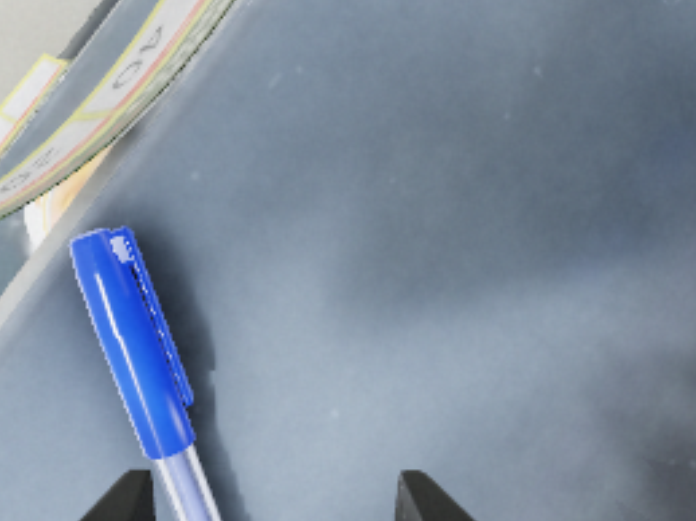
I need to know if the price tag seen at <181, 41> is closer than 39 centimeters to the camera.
Yes
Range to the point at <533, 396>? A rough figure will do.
~22 centimeters
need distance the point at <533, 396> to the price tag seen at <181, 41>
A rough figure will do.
~11 centimeters
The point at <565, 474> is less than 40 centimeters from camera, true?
Yes
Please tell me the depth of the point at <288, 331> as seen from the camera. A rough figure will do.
~19 centimeters
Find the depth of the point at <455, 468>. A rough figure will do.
~22 centimeters
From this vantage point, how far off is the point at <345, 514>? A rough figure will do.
~20 centimeters
